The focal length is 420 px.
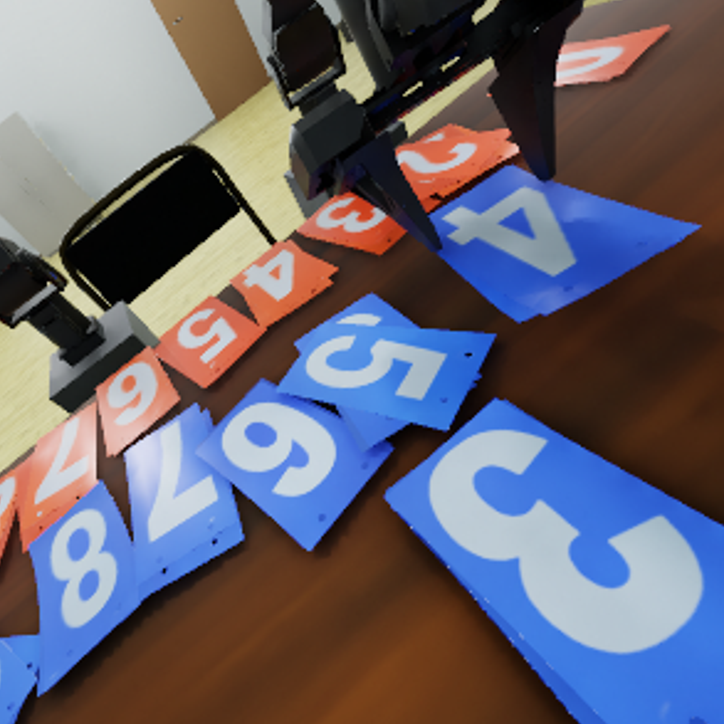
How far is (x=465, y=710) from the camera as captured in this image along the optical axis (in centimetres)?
14.8

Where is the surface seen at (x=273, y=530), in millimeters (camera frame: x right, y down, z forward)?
(-57, 107, 238)

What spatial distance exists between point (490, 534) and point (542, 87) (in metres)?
0.25

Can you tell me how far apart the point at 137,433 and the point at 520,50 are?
387 mm

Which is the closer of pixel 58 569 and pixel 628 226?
pixel 628 226

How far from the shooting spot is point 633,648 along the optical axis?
0.14m

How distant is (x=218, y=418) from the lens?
334 millimetres

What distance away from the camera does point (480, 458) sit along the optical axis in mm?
208

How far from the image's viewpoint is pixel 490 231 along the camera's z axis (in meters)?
0.29

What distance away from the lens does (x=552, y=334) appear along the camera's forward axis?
271 mm

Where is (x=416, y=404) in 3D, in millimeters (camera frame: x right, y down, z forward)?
(29, 31, 257)

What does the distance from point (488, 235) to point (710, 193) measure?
140 mm

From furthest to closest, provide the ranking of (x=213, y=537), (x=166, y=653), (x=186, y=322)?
1. (x=186, y=322)
2. (x=213, y=537)
3. (x=166, y=653)

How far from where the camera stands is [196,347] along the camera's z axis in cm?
42.6

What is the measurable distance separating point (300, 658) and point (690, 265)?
0.30 meters

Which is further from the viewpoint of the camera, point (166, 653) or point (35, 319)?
point (35, 319)

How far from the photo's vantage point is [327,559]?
8.35 inches
